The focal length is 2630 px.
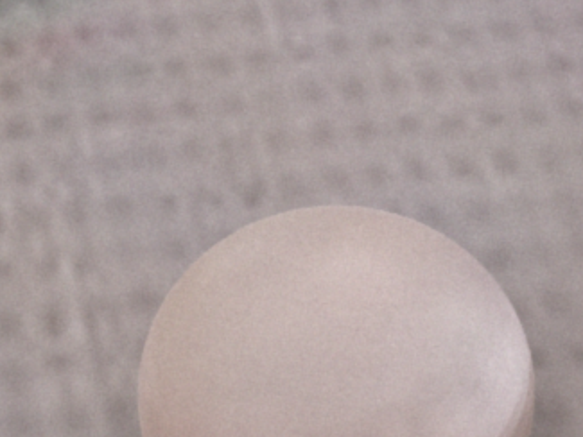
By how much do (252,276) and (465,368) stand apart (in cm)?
3.6

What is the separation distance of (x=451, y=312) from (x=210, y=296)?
0.038 m

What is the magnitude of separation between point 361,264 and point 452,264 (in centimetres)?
1.6

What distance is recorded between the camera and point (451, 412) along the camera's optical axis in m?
0.399

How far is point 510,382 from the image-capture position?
408 millimetres

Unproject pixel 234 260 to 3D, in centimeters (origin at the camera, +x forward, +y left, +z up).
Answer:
(41.3, 0.9, -0.7)

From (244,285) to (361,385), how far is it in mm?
26

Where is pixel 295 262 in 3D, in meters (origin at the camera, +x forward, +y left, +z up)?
(0.408, -0.001, -0.007)

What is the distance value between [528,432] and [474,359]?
0.019 meters

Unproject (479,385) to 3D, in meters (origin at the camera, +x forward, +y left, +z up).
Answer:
(0.403, -0.029, -0.026)

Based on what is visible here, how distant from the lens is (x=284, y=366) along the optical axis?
397mm

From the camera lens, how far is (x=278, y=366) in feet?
1.304

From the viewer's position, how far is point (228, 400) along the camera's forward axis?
39.9cm

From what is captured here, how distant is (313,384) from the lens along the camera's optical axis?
1.298ft

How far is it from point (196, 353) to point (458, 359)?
4.0 centimetres

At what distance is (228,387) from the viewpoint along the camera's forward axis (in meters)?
0.400

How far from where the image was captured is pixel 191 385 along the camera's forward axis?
15.91 inches

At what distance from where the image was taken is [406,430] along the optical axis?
1.299ft
